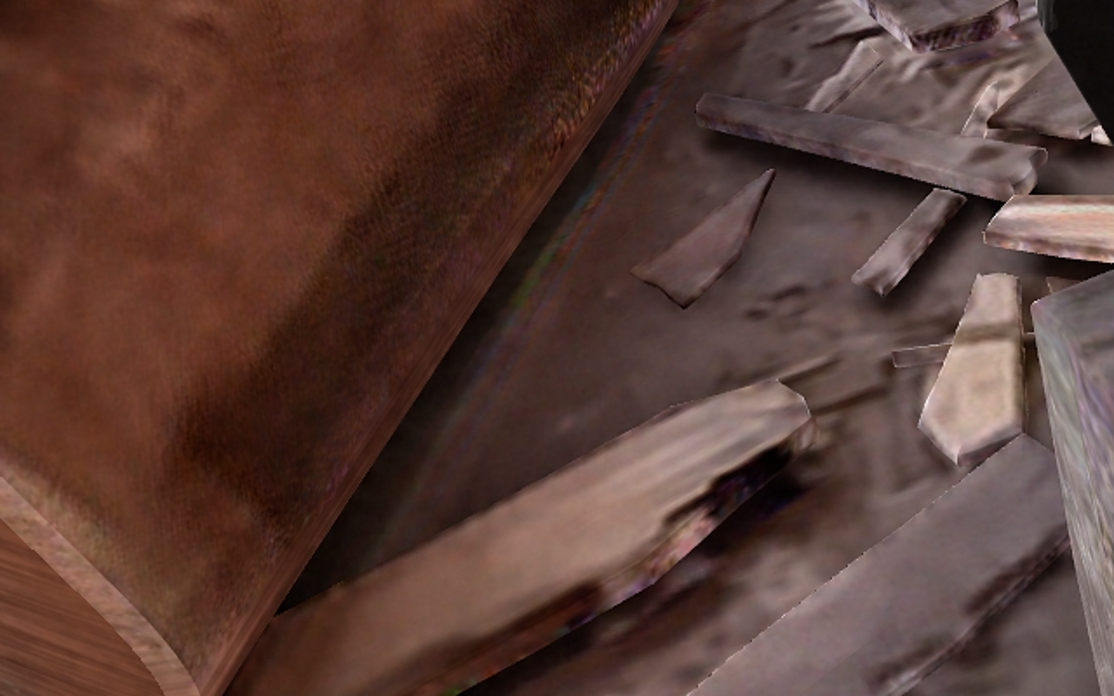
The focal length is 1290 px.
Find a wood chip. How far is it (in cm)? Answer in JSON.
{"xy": [952, 411], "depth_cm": 24.9}
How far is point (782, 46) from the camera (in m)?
0.375
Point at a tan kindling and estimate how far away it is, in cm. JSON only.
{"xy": [1078, 228], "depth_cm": 26.4}
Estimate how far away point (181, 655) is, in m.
0.215
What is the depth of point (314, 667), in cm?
24.0
